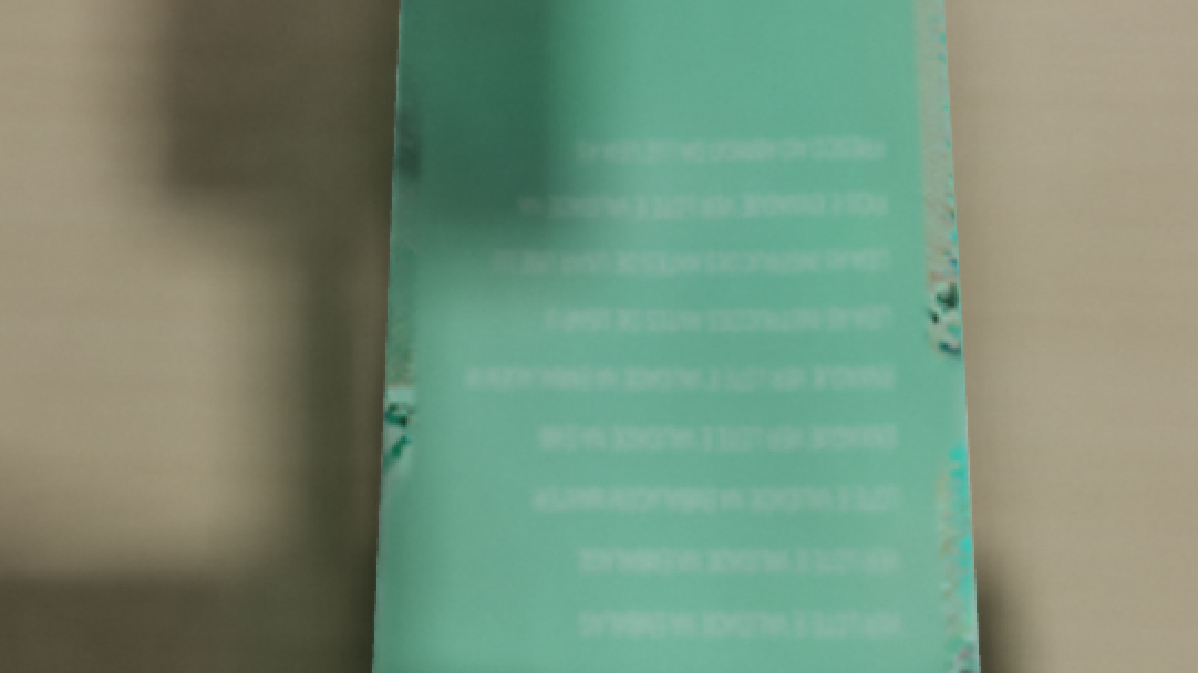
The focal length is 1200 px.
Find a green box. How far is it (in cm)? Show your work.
Location: (647, 660)
Edges: (379, 532), (972, 532)
Size in pixels = 972 - 379 = 593 px
True size ≈ 4.7 cm
Depth = focal length * true size / size in pixels = 1200 * 4.7 / 593 = 9.5 cm
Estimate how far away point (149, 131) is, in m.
0.135
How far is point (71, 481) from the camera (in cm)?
12.7
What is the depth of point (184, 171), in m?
0.134
